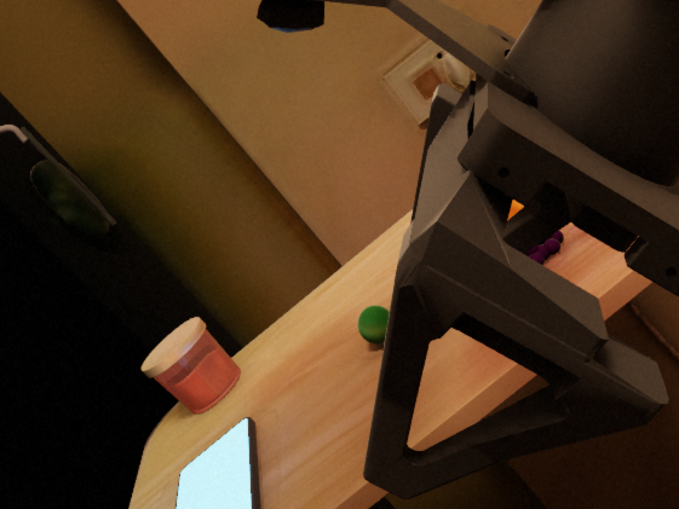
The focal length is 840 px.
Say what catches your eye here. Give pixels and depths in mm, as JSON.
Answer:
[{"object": "phone", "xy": [207, 499], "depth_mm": 586}, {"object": "tub", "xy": [196, 380], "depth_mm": 765}]

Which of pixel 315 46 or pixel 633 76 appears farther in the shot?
pixel 315 46

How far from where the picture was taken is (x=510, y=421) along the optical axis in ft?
0.67

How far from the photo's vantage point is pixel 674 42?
0.19 meters

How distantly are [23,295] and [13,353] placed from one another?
0.07m

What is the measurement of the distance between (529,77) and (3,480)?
1.01 meters

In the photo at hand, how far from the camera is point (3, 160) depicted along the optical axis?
39.44 inches

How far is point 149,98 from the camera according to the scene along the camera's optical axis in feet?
3.64

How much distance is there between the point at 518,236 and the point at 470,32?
0.10m

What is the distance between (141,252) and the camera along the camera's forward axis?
1142 millimetres

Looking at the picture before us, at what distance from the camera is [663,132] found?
198 mm

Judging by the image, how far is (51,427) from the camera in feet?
3.34

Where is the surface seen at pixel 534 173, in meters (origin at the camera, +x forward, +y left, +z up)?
(0.182, -0.042, 0.018)

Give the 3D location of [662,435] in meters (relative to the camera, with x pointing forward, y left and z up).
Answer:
(1.163, -0.459, -0.257)

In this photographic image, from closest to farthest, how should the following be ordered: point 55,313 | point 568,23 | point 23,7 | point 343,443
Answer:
point 568,23
point 343,443
point 55,313
point 23,7

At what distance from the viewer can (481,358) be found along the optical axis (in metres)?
0.50

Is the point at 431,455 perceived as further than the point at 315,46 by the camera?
No

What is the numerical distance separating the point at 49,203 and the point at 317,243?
35.1 cm
